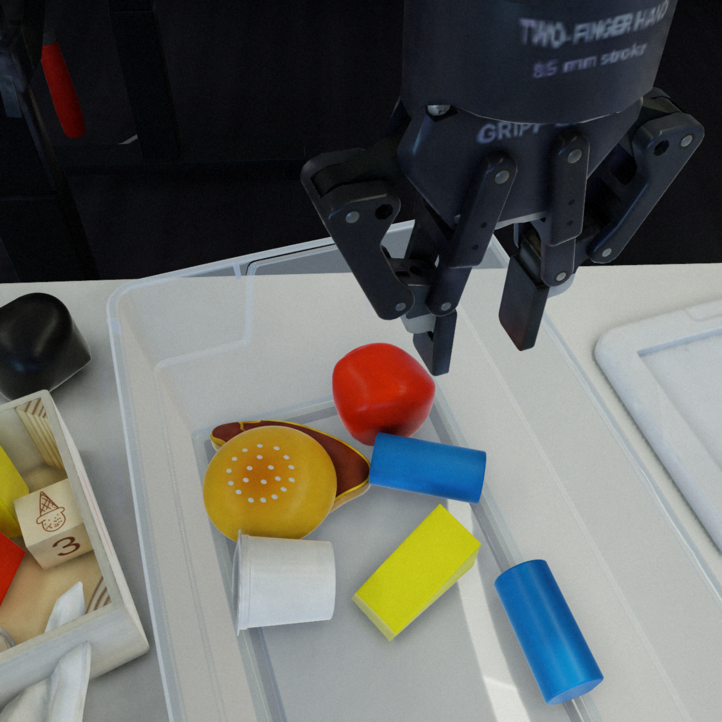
Depth to the orange toy bun at (255, 499), please. (Unit: cm)
39.8 centimeters.

Of the blue cylinder at (440, 461) and pixel (86, 253), which one is farther from the camera?
Pixel (86, 253).

Which is farther from the spot the photo was taken from, the white cup at (267, 580) or the red rounded toy at (369, 403)?
The red rounded toy.

distance from the white cup at (267, 580) to the yellow block at (452, 555)? (Unit: cm)
9.5 centimeters.

Looking at this photo, what's the depth of the yellow block at (452, 555)? (Unit: cm)
39.1 centimeters.

What is the direct line distance between pixel (642, 90) and the blue cylinder at (440, 461)? (Unit: cm)
24.2 centimeters.

Determine whether pixel (470, 477) is located at a distance greater than 18 centimeters from the camera. (Y/N)
Y.

Which is the far one, pixel (642, 90) or pixel (317, 490)?
Pixel (317, 490).

